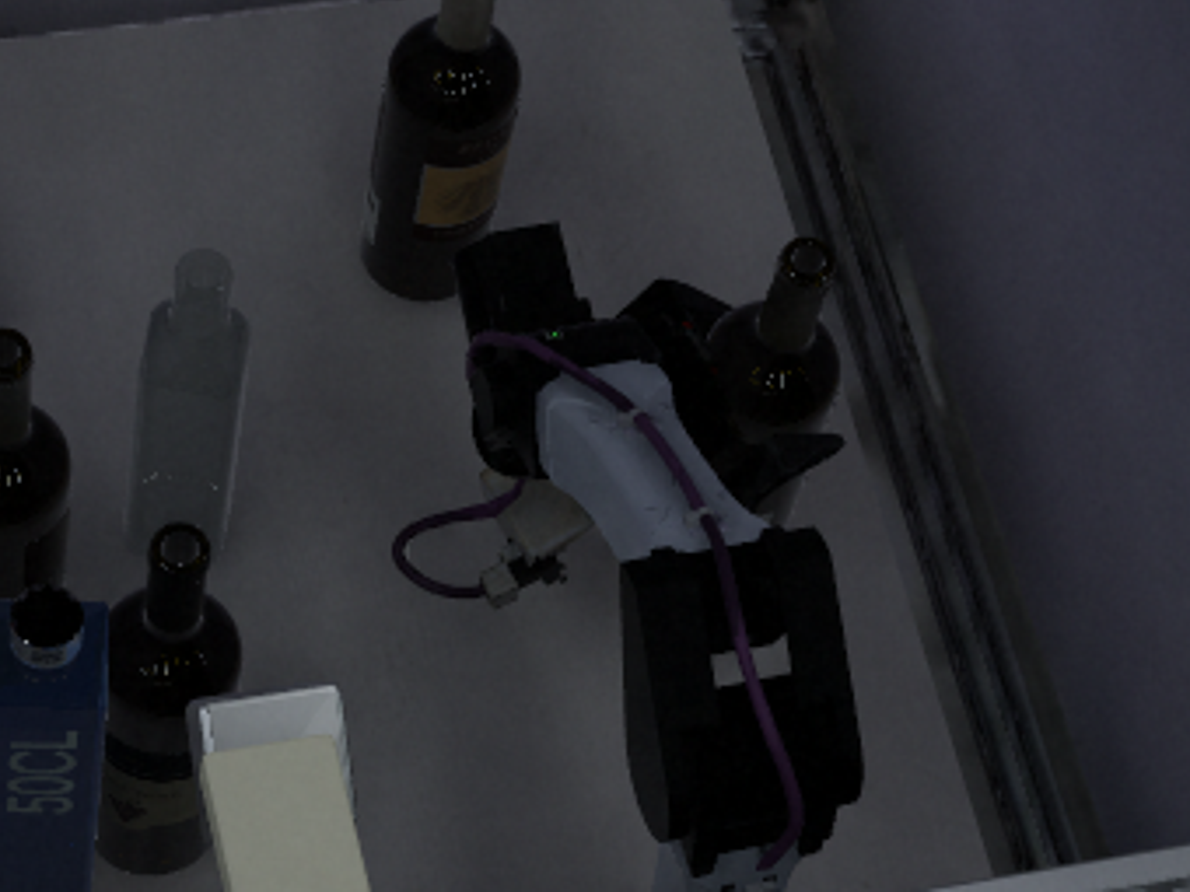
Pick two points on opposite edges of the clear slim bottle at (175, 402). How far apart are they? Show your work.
Physical span ≈ 5.4 cm
Opposite edges: (137, 398), (241, 411)
Apparent span = √((241 - 137)² + (411 - 398)²) = 105 px
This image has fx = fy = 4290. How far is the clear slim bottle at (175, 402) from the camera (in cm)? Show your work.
Distance = focal length × physical span / apparent span = 4290 × 5.4 / 105 = 220.6 cm
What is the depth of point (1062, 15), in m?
2.300
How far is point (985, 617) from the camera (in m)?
2.443
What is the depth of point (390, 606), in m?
2.361
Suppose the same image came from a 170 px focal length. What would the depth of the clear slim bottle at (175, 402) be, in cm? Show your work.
Distance = focal length × physical span / apparent span = 170 × 5.4 / 105 = 8.7 cm
